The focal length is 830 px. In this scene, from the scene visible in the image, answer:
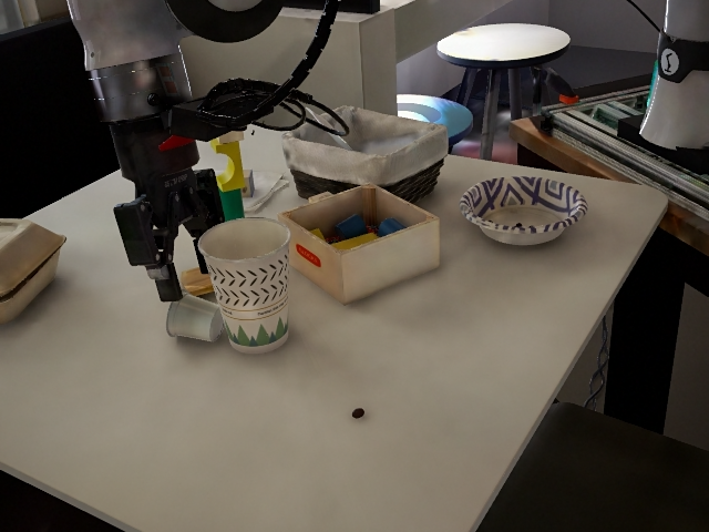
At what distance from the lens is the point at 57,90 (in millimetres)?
1758

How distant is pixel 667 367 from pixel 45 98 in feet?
4.339

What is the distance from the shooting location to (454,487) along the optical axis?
64.4 cm

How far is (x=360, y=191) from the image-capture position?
99.9 cm

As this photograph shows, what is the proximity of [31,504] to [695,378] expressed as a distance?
55.23 inches

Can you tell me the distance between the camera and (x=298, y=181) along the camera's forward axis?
111.0cm

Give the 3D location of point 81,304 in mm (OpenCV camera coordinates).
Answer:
(-303, 42, 921)

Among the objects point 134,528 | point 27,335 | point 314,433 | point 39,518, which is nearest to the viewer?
point 134,528

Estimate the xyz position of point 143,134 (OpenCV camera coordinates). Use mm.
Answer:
(-190, -118, 745)

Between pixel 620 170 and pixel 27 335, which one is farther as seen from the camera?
pixel 620 170

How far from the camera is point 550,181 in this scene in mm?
1036

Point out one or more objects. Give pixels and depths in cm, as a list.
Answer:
- yellow arch block [230, 181]: 101.0 cm
- white patterned coffee cup [256, 248]: 83.5 cm
- white napkins [273, 182]: 117.0 cm
- bowl [565, 210]: 101.0 cm

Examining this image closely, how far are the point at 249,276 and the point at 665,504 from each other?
1.891 feet

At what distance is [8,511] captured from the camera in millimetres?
1346

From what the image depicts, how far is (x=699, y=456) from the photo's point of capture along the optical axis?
104.1cm

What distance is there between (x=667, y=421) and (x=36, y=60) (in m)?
1.521

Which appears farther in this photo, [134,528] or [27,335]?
[27,335]

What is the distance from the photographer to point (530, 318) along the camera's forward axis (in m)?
0.839
